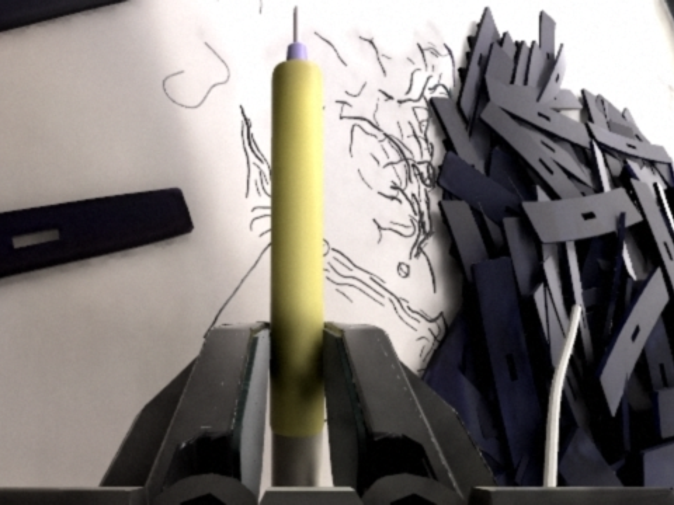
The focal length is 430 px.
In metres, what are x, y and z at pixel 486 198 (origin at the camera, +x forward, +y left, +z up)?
(0.239, -0.078, 0.029)

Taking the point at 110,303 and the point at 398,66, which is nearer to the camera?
the point at 110,303

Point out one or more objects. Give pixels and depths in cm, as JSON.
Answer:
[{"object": "off-white cord", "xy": [563, 355], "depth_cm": 19.2}, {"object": "dark grey strip", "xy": [631, 345], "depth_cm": 21.7}]

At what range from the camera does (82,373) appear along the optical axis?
11.9 centimetres

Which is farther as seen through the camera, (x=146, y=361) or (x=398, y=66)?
(x=398, y=66)

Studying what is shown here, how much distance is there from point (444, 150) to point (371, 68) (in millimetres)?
60

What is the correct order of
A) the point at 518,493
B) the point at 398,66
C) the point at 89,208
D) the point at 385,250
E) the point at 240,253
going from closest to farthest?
the point at 518,493
the point at 89,208
the point at 240,253
the point at 385,250
the point at 398,66

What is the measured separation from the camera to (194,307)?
0.143 m

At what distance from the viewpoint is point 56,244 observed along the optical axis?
0.120 metres

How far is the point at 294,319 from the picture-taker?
0.091m

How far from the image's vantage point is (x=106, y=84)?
142 millimetres

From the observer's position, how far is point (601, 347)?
22.0cm

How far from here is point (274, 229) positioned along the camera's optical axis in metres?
0.095

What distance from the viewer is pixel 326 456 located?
16.0cm

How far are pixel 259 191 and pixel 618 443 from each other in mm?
184

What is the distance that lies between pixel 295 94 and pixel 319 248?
0.035 m

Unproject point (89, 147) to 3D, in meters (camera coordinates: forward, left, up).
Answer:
(0.134, 0.081, 0.034)

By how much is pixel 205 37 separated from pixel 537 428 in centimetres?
22.3
